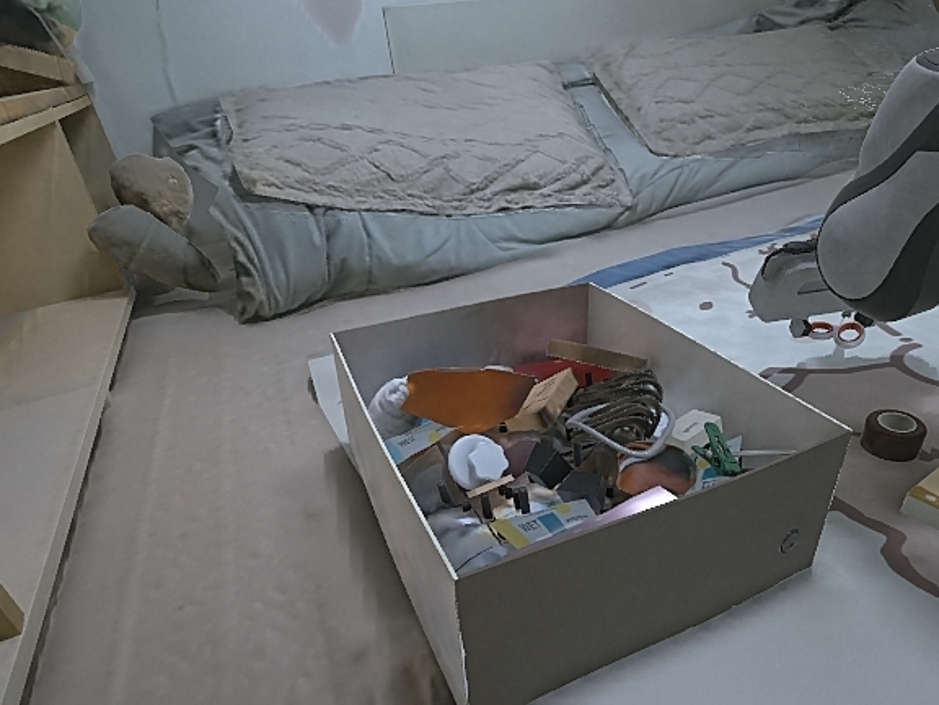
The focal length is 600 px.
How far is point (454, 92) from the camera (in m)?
1.247
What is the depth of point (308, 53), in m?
1.262
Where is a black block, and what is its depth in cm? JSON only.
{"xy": [543, 461], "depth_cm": 43.6}
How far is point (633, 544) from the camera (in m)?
0.322
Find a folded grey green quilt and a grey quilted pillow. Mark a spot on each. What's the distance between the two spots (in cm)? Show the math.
Folded grey green quilt: pixel (274, 237), depth ≈ 88.6 cm
Grey quilted pillow: pixel (281, 136), depth ≈ 100.4 cm
Gap in the image plane ≈ 19.7 cm
Depth gap = 100.4 - 88.6 = 11.8 cm
Total distance = sqrt(gap in the image plane^2 + depth gap^2) = sqrt(19.7^2 + 11.8^2) = 23.0 cm
